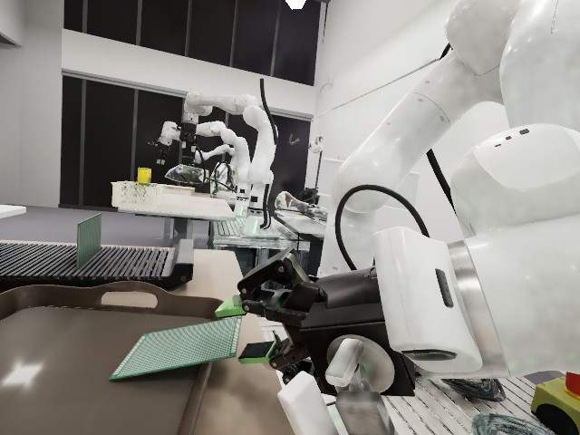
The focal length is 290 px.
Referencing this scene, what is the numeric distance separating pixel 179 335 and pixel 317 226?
1556 mm

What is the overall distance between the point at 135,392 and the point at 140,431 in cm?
4.5

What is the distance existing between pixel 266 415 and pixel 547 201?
0.269 m

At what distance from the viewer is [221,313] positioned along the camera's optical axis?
280mm

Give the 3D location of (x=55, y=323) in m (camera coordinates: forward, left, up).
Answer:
(0.349, 0.287, -0.129)

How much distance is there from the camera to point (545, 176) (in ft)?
0.568

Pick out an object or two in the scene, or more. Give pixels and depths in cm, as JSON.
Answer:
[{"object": "green circuit board", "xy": [188, 346], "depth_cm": 30.4}]

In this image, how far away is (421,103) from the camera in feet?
1.714

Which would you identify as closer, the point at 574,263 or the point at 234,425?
the point at 574,263

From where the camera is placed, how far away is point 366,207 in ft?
1.607

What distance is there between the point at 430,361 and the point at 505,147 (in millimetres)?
158

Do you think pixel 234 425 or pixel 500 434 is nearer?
pixel 234 425

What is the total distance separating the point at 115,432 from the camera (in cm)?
21.8

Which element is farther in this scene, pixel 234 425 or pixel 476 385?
pixel 476 385

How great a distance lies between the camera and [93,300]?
0.396m

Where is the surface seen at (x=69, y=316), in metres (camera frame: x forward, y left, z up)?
(0.367, 0.284, -0.128)

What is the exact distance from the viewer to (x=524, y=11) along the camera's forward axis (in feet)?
1.190

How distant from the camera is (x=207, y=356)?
0.281 meters
